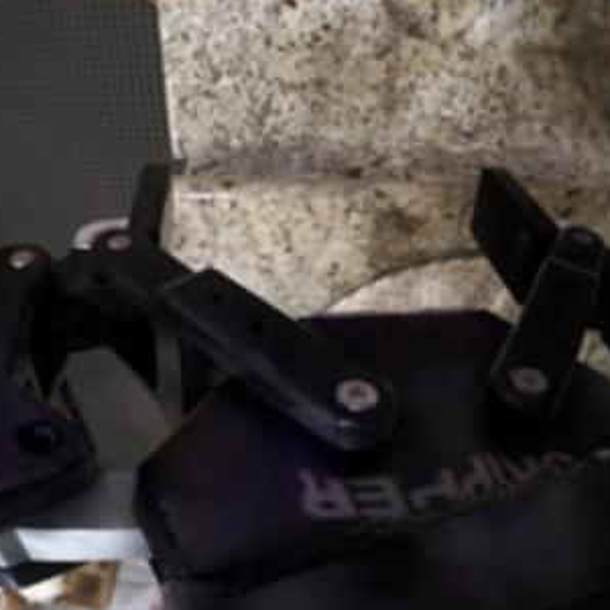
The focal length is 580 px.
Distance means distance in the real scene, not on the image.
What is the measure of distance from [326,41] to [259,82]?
0.264 feet

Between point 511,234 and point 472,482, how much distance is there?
86 millimetres

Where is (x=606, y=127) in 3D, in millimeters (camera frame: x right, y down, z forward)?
(351, -184, 584)

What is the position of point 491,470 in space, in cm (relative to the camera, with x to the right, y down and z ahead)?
(2.5, 2.3, 7.4)

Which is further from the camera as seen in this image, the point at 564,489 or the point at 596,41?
the point at 596,41

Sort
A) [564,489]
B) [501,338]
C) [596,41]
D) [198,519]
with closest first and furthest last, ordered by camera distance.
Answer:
[564,489] → [198,519] → [501,338] → [596,41]

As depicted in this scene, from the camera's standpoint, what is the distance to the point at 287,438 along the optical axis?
0.077m

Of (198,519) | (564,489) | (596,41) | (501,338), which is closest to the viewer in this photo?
(564,489)

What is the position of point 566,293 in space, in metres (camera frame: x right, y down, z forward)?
(0.046, 0.000, 0.096)

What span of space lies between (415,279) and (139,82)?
1.139 meters

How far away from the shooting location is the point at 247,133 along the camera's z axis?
1.939ft

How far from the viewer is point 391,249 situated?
1.818ft

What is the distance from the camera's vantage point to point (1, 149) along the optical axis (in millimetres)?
1550

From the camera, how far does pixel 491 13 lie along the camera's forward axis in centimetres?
49.5

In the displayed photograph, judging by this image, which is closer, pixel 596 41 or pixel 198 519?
pixel 198 519

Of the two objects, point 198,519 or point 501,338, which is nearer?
point 198,519

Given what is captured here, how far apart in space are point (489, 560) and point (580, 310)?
6.5 centimetres

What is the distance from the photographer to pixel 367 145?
0.602m

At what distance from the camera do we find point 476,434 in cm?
7.9

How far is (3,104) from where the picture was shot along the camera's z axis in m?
1.441

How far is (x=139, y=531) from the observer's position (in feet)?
0.231

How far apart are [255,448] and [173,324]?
1.02 inches
